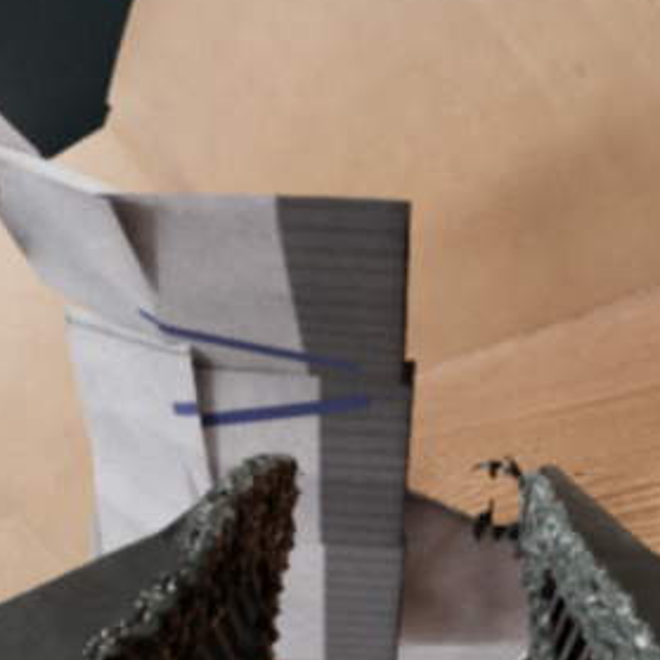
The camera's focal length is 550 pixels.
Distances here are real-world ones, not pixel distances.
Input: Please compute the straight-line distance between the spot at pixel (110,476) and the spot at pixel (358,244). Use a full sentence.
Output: Measured in 3D, the distance from the spot at pixel (110,476) to the spot at pixel (358,244) is 18.7 cm.
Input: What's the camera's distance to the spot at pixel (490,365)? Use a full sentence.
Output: The estimated depth of the spot at pixel (490,365) from the camera is 67.4 cm.
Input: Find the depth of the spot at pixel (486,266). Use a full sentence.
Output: From the lens, the spot at pixel (486,266) is about 63.3 cm away.
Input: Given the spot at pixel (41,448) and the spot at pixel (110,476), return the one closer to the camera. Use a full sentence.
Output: The nearer to the camera, of the spot at pixel (41,448) and the spot at pixel (110,476), is the spot at pixel (110,476).
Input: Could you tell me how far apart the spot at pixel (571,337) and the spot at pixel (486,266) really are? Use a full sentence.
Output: From the spot at pixel (571,337) to the spot at pixel (486,266) it is 13.6 cm.
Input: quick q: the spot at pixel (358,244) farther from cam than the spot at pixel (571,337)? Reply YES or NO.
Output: NO
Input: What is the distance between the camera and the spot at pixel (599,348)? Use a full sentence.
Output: By my estimate, the spot at pixel (599,348) is 50.0 cm from the camera.
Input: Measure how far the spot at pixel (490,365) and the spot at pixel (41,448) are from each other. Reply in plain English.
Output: Straight-line distance, the spot at pixel (490,365) to the spot at pixel (41,448): 72.5 cm.
